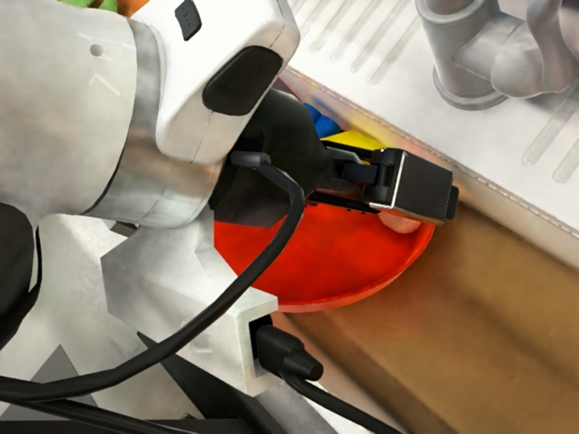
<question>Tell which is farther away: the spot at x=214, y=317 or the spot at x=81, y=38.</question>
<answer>The spot at x=81, y=38.</answer>
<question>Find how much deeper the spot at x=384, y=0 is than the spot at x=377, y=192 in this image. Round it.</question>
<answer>~10 cm.</answer>
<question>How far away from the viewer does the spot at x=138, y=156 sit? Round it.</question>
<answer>~22 cm.</answer>
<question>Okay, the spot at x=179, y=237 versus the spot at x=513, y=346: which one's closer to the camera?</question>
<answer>The spot at x=179, y=237.</answer>
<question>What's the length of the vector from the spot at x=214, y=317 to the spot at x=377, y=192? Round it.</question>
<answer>~13 cm.</answer>
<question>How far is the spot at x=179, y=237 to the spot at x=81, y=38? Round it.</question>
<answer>~10 cm.</answer>
